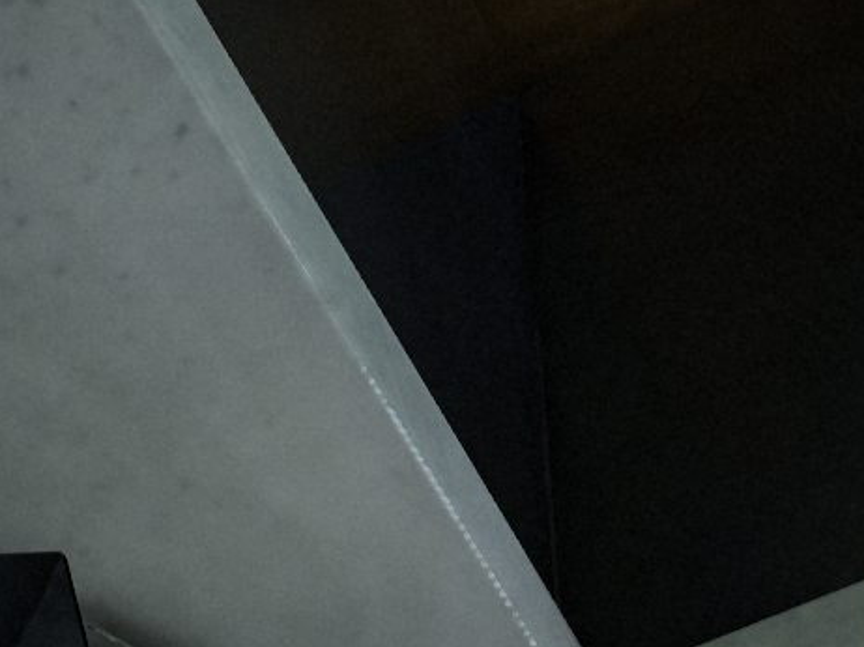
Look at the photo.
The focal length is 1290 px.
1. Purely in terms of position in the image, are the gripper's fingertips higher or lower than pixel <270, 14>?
lower
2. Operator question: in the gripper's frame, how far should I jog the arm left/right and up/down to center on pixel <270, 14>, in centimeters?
left by 9.2 cm; down by 4.7 cm
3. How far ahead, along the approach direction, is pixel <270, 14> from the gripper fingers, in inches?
13.1 in
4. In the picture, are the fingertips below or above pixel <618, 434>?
below
